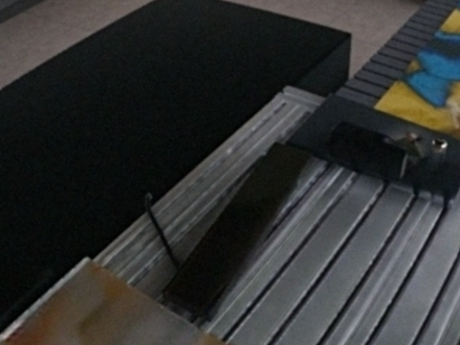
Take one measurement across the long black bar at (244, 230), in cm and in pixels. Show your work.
Physical size: about 5.8 cm
Endpoints: (219, 214), (262, 242)
Apparent size = sqrt((262 - 219)^2 + (242 - 214)^2) = 51 px
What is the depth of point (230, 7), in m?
1.185
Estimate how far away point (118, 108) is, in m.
0.896
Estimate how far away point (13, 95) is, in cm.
95.5
